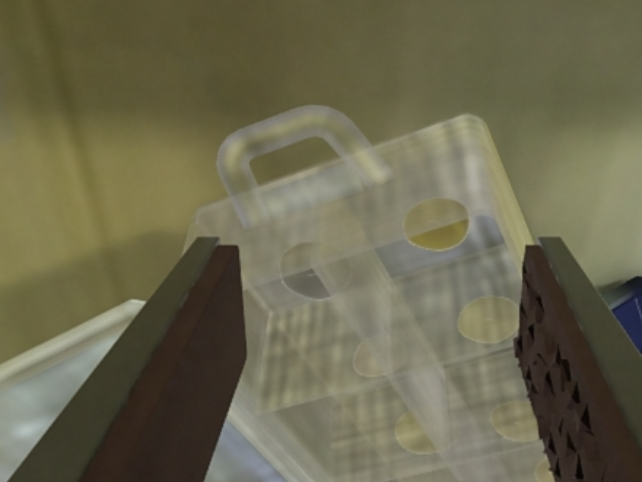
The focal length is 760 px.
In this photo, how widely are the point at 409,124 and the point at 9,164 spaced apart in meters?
0.08

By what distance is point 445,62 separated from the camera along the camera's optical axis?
0.13 meters

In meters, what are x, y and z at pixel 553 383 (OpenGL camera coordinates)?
(0.028, -0.017, -0.089)

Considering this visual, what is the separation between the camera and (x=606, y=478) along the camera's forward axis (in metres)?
0.07

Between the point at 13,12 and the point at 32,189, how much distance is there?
3.8cm

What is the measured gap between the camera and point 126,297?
175 millimetres

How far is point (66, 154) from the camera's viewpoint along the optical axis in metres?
0.15

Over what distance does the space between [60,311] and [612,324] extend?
0.438 ft

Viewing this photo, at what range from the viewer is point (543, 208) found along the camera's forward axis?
0.496ft

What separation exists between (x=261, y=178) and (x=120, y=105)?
29 mm

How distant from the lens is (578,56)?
0.13 metres

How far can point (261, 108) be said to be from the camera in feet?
0.46

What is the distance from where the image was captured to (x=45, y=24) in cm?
13.1

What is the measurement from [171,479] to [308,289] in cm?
7.7

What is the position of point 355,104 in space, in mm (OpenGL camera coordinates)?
(6, 25, -137)

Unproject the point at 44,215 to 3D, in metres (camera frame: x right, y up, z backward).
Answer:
(-0.056, 0.005, -0.160)

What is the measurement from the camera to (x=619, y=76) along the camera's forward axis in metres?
0.13
